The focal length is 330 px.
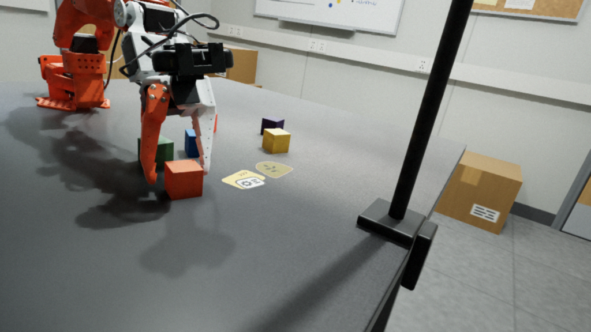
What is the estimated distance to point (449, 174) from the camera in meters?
0.52

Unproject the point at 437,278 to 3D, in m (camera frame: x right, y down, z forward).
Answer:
(0.634, 0.505, 1.461)

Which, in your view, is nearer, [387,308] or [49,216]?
[49,216]

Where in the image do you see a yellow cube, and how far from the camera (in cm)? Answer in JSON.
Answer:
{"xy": [273, 136], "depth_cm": 46.9}

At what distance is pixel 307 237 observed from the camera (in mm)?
293

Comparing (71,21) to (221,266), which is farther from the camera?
(71,21)

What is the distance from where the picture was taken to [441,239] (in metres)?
1.79

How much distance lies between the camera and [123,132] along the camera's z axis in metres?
0.47

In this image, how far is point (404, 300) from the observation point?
1.30m

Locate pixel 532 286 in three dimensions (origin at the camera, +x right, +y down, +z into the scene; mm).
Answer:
(1104, 562, 1517)

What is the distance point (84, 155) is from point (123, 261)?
208mm

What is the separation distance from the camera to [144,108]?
0.32 m

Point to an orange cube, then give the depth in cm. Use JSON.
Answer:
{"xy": [182, 182], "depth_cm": 31.3}

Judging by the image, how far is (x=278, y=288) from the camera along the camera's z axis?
22.9cm

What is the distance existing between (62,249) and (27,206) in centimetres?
7.4

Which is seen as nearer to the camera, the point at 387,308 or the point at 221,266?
the point at 221,266

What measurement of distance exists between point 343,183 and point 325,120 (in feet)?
1.10

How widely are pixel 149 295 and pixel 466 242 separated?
6.327 feet

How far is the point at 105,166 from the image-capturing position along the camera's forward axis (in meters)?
0.36
